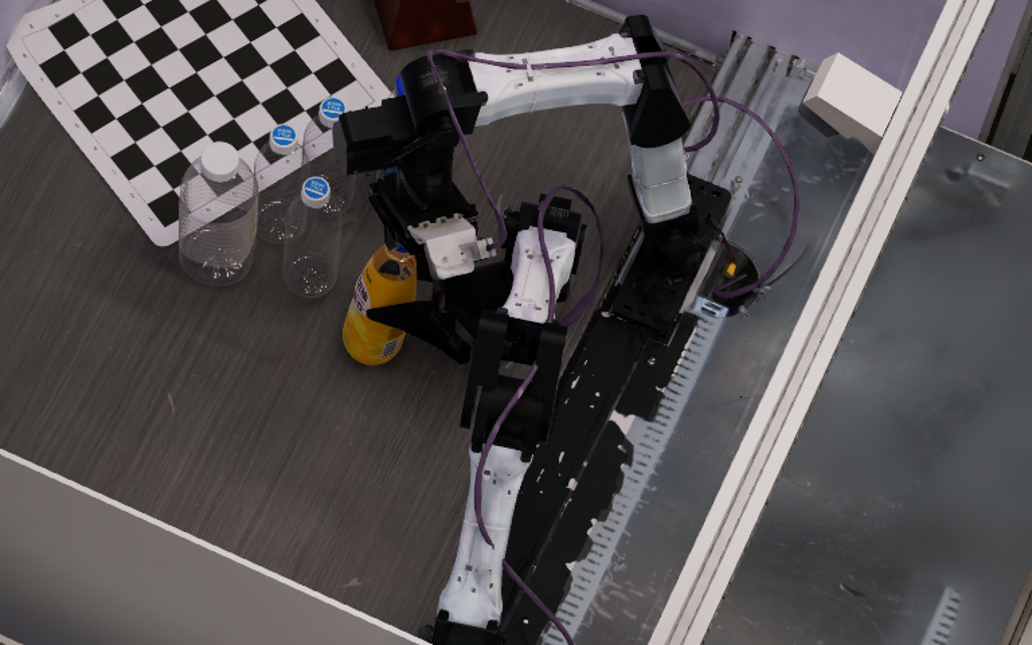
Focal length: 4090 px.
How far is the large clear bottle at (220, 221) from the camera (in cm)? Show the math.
Actual span ≈ 8.7 cm
Edges: (179, 221), (256, 221)
Span in pixels = 256 − 179 = 77 px
Distance from the camera = focal length × actual span / span in pixels = 4090 × 8.7 / 77 = 462.1 cm
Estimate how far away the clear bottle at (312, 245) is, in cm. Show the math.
Actual span ≈ 6.0 cm
Edges: (284, 244), (339, 247)
Span in pixels = √((339 − 284)² + (247 − 244)²) = 55 px
Distance from the camera = focal length × actual span / span in pixels = 4090 × 6.0 / 55 = 446.2 cm
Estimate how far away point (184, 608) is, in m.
3.536
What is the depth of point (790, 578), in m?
4.453
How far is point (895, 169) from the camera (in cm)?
356.5
